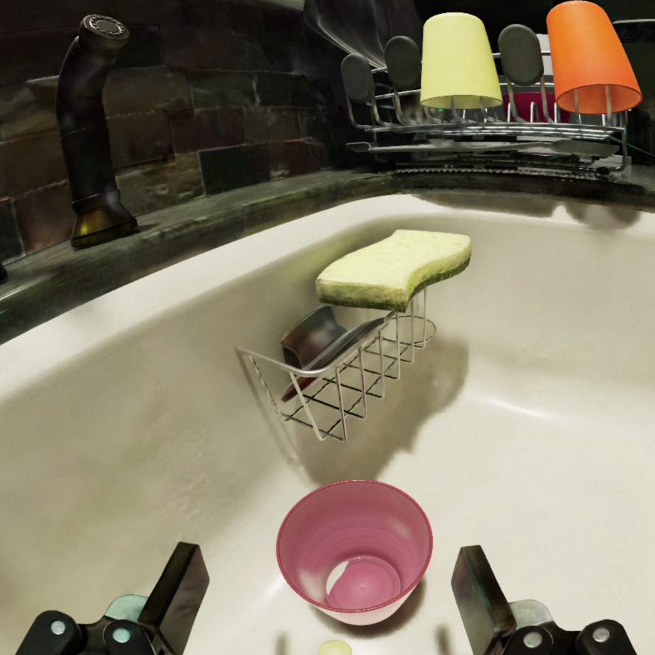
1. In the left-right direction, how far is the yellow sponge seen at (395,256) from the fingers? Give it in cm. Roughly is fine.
right 5 cm
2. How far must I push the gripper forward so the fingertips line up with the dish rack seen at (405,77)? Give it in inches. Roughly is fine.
about 9 in
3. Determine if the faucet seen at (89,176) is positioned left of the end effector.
yes
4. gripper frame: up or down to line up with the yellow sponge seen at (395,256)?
up
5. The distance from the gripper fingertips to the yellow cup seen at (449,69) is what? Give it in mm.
about 325 mm
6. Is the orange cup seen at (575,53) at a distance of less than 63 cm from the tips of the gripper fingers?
yes
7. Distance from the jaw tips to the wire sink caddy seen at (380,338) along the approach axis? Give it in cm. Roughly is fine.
about 11 cm
